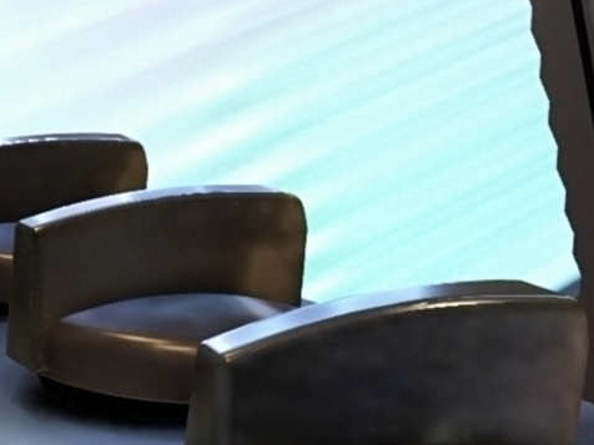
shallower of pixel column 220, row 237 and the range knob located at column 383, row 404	the range knob located at column 383, row 404
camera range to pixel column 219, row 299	0.22 m
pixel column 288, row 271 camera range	0.23 m
